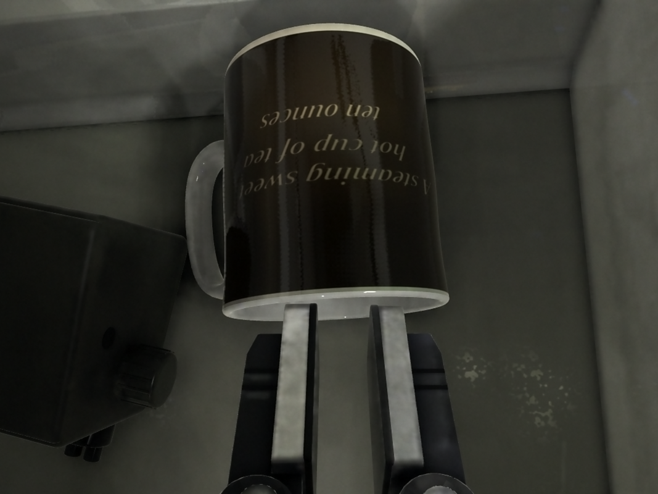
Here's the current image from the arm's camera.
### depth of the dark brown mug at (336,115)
8.0 inches

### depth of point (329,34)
8.2 inches

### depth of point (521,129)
11.0 inches

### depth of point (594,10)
9.4 inches

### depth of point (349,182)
7.8 inches

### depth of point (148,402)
9.4 inches

